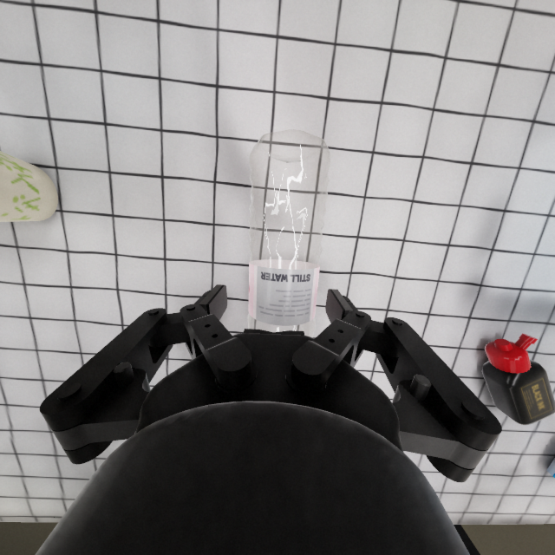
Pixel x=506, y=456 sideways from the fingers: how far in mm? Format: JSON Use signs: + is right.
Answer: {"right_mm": 316}
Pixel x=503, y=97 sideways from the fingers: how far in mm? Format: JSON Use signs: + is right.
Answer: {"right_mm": 199}
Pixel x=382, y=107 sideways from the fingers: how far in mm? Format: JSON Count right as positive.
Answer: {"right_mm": 92}
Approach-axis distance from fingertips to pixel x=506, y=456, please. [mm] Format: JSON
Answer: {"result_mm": 10}
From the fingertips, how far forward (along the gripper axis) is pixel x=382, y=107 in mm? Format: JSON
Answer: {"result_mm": 56}
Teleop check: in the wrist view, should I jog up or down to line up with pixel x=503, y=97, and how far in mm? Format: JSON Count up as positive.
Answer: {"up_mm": 164}
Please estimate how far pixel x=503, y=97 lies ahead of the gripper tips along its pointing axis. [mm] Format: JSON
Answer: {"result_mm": 62}
